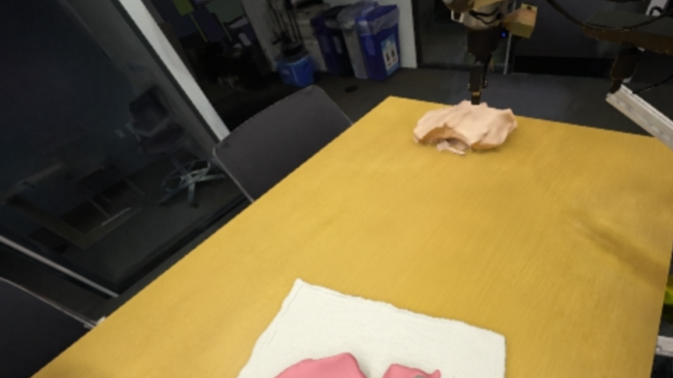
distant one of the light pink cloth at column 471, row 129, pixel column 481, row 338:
The light pink cloth at column 471, row 129.
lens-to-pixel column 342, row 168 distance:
0.860 metres.
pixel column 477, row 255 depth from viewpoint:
0.500 metres.
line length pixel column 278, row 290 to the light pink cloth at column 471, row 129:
0.637 metres.
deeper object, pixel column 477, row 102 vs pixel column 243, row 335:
Pixel column 477, row 102.
